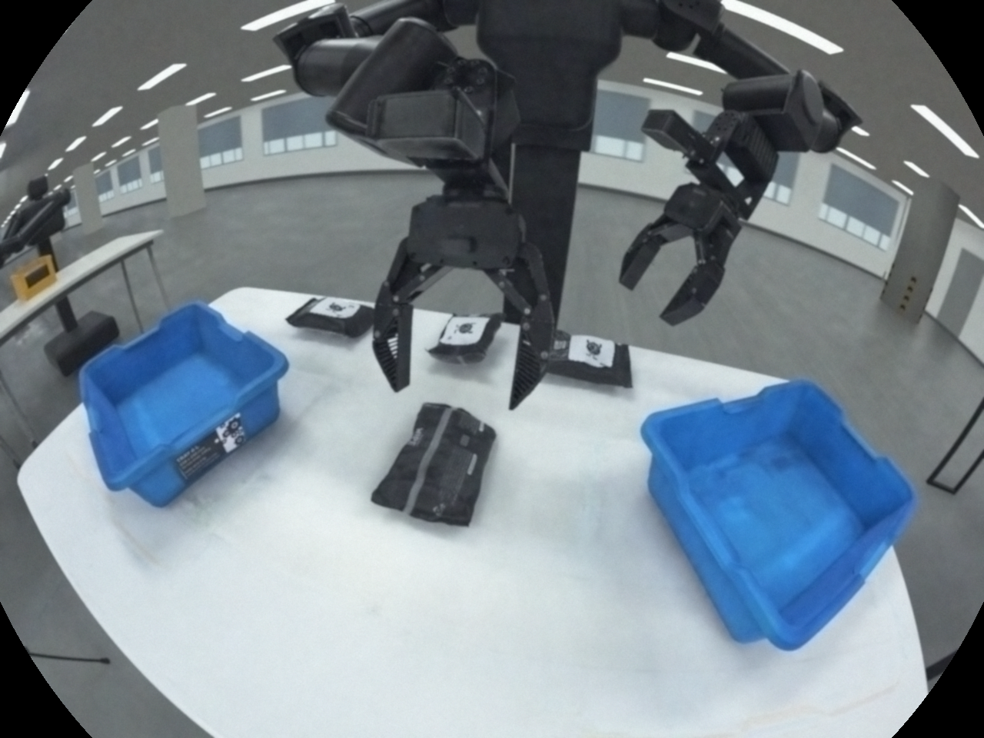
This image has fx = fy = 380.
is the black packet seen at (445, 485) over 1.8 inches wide Yes
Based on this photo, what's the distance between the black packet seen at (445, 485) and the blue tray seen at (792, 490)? ~15.6 inches
